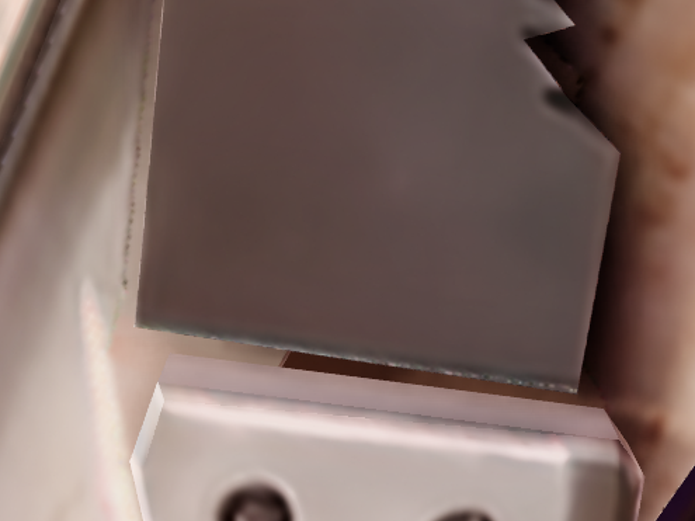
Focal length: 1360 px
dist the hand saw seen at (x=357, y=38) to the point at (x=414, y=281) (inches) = 1.2
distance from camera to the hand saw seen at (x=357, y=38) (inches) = 6.6
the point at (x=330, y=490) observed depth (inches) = 6.8
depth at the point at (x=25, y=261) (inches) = 7.3
